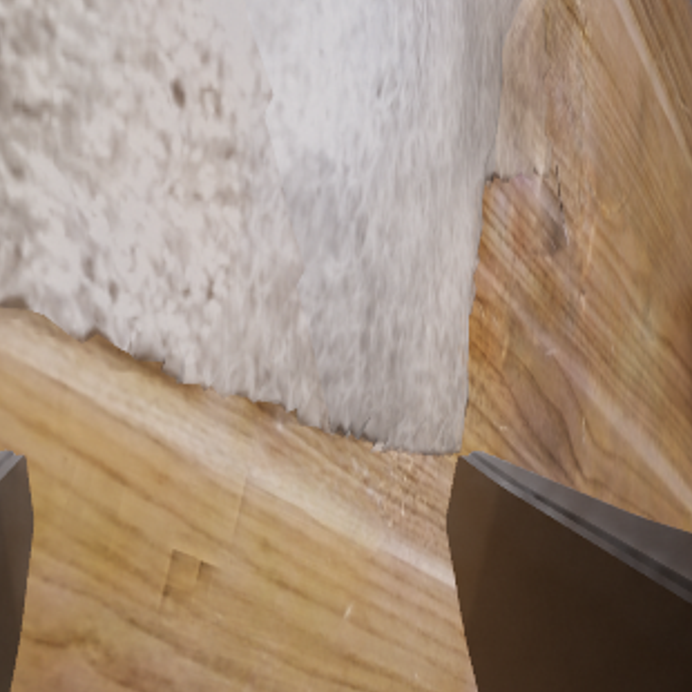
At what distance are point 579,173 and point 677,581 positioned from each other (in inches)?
19.93

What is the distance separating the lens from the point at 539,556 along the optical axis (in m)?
0.108

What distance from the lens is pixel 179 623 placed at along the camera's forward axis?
1.031 feet

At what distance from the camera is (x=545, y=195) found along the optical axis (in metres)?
0.537

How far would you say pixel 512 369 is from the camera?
51.3 cm

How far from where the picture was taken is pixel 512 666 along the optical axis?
0.119 metres

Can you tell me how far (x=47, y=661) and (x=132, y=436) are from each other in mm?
50

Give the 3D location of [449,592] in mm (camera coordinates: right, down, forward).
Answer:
(35, 84, 470)

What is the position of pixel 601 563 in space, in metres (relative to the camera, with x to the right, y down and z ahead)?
(0.017, 0.015, 0.094)

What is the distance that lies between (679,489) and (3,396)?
1.944 feet

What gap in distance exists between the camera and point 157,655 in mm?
307

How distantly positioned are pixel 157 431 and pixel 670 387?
19.71 inches

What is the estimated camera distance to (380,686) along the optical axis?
42.2 centimetres

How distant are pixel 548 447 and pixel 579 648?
0.464m

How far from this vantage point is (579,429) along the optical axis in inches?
23.52

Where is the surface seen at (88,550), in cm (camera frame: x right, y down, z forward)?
(-5.5, 4.3, 27.9)

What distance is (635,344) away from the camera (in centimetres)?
67.5
